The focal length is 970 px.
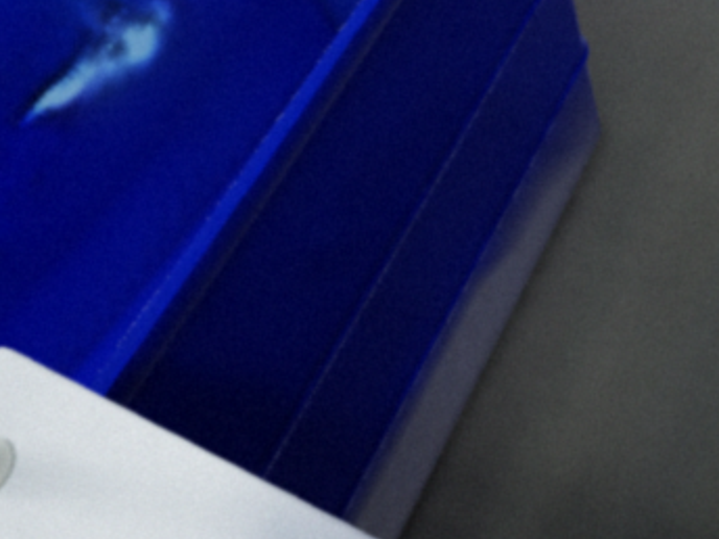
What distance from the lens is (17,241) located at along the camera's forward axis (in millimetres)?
1369

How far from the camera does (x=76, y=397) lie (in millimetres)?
535

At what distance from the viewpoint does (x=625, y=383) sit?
117.5cm

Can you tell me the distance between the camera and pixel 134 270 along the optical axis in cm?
152.6

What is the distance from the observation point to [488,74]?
1021 millimetres

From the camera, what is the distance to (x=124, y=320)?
1520mm

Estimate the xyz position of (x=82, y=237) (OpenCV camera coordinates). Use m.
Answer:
(-0.369, -0.051, 1.440)

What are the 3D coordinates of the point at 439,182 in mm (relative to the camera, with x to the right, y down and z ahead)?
(87, -92, 1007)

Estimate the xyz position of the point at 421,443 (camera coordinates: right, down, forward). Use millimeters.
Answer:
(80, 203, 1169)

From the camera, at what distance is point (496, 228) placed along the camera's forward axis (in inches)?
45.14

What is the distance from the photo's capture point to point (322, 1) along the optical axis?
63.32 inches

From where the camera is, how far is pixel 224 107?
1544mm
